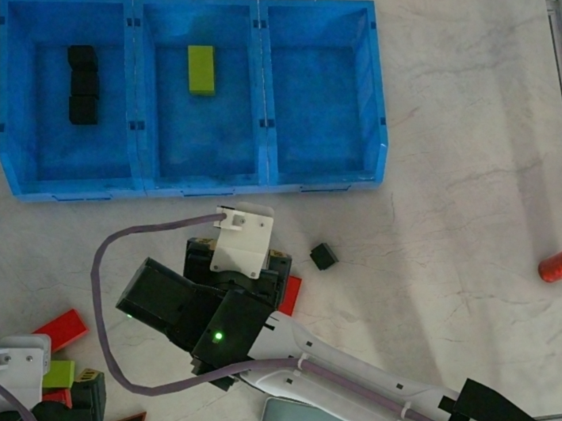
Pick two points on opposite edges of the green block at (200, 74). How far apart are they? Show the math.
Real size ≈ 6.6 cm
Opposite edges: (200, 45), (201, 93)
Apparent size = √((201 − 200)² + (93 − 45)²) = 48 px
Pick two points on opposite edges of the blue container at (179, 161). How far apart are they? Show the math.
Real size ≈ 15.1 cm
Opposite edges: (136, 97), (263, 93)
Apparent size = √((263 − 136)² + (97 − 93)²) = 127 px
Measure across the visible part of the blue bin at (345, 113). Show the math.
Real size ≈ 15.0 cm
Opposite edges: (264, 96), (382, 90)
Apparent size = √((382 − 264)² + (96 − 90)²) = 118 px
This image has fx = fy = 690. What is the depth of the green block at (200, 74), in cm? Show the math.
Depth = focal length × real size / apparent size = 690 × 6.6 / 48 = 94.9 cm
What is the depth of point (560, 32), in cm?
116.2
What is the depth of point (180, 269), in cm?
91.0
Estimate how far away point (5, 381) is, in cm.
67.8
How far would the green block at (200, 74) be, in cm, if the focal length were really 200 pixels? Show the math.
Depth = focal length × real size / apparent size = 200 × 6.6 / 48 = 27.5 cm
